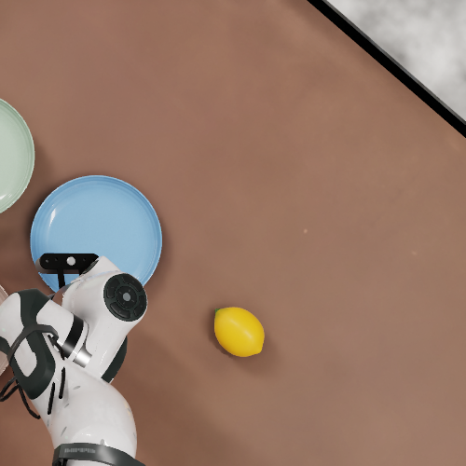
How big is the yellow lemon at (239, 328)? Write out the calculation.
Physical size ≈ 7.2 cm
Endpoints: (239, 307), (239, 355)
Apparent size = 355 - 307 = 48 px
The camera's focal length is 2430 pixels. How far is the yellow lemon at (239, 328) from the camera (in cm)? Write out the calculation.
Depth = focal length · physical size / apparent size = 2430 · 7.2 / 48 = 364.5 cm
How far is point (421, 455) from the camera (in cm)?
367.2
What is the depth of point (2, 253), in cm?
371.4
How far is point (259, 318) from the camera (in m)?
3.698
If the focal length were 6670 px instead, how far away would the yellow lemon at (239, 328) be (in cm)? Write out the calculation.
Depth = focal length · physical size / apparent size = 6670 · 7.2 / 48 = 1000.5 cm
